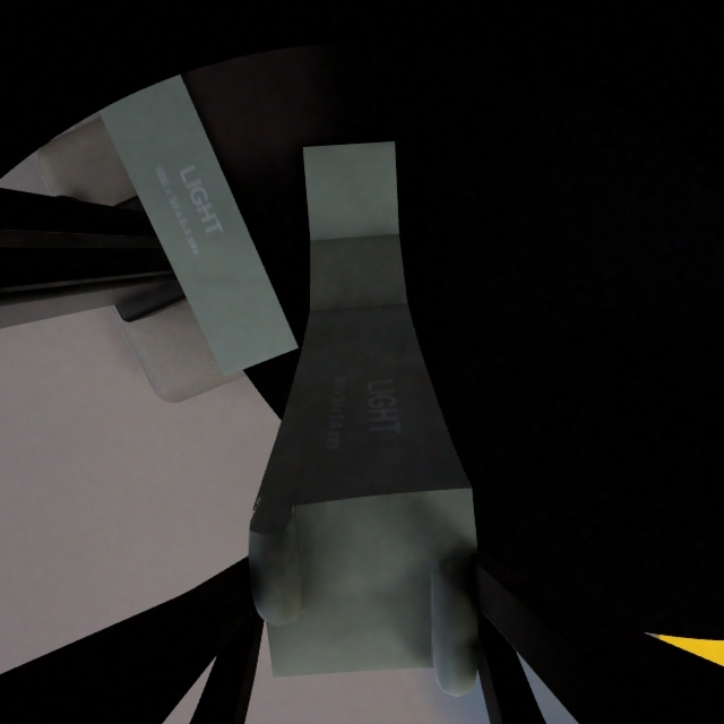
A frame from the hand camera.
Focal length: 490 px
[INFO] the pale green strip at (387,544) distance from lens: 12 cm.
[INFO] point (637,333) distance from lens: 29 cm.
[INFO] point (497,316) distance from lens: 29 cm.
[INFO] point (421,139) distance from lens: 27 cm.
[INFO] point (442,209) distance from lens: 27 cm.
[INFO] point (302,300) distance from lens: 29 cm.
